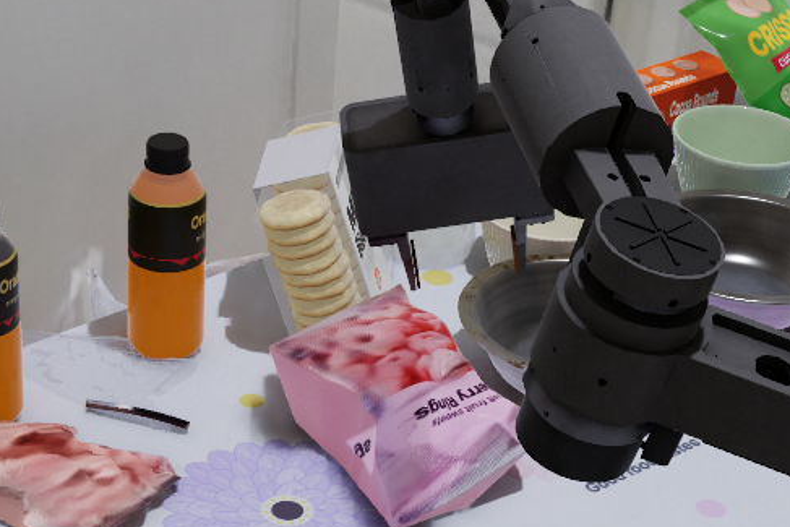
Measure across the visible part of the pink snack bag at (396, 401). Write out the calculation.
True size ≈ 11.4 cm
Edges: (334, 457), (458, 347)
Size in the image = √((458 − 334)² + (457 − 347)²) = 166 px
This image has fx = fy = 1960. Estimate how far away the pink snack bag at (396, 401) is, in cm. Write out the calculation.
Distance = focal length × true size / size in the image = 1960 × 11.4 / 166 = 134.6 cm
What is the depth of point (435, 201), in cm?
130.5
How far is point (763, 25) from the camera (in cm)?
175.8
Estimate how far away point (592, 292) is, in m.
0.949
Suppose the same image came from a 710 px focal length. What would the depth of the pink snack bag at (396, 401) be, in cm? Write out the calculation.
Distance = focal length × true size / size in the image = 710 × 11.4 / 166 = 48.8 cm
